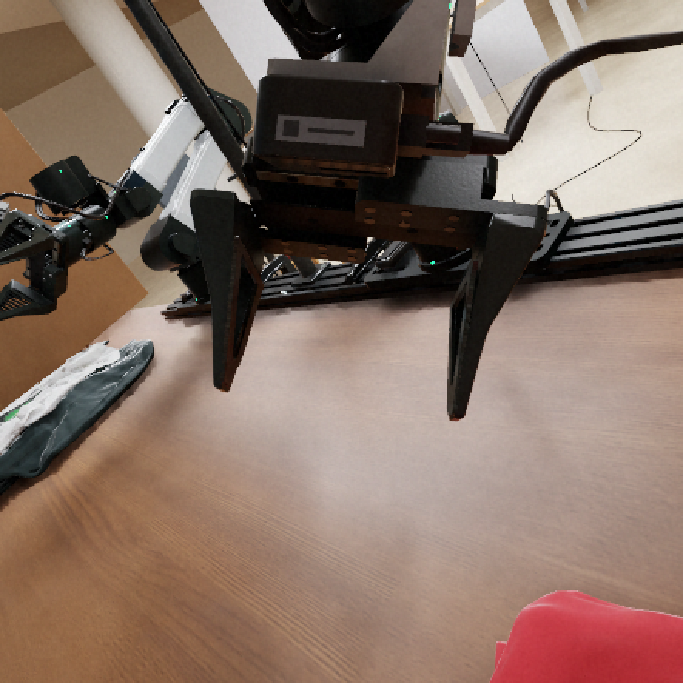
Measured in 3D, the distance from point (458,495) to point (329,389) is 19 centimeters.
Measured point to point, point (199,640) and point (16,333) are 107 centimeters apart.
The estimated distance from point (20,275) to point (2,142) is 31 centimeters.
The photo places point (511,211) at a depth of 20 centimeters.
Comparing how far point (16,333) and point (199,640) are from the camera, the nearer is point (199,640).
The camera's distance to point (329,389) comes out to 50 centimeters.
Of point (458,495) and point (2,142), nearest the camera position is point (458,495).
